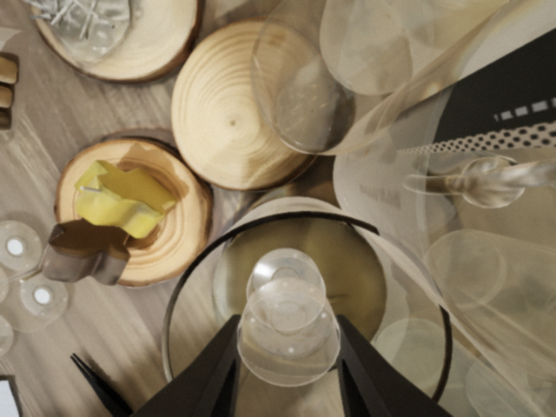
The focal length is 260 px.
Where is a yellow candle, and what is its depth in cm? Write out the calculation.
Position in the image: (105, 202)
Edges: (85, 171), (153, 227)
Size in the image = sqrt((153 - 85)^2 + (227 - 171)^2) = 88 px
Actual size ≈ 4.2 cm
Depth = focal length * actual size / size in the image = 260 * 4.2 / 88 = 12.4 cm
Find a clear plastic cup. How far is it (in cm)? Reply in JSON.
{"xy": [278, 348], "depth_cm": 11.0}
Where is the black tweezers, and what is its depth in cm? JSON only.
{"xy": [97, 385], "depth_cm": 18.7}
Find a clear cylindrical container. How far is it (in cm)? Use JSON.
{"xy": [284, 76], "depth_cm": 14.9}
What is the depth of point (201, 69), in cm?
15.3
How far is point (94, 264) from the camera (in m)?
0.136
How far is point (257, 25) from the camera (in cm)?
14.9
